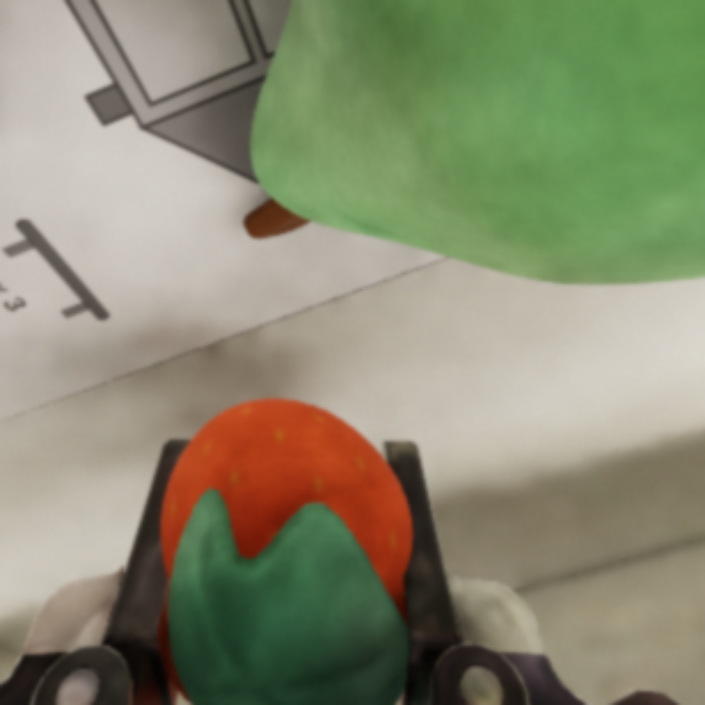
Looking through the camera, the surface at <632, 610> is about 336 millimetres away.
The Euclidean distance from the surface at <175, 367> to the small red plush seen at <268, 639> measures 71 millimetres.
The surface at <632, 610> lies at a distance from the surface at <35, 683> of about 327 millimetres.
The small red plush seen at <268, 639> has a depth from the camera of 80 millimetres.
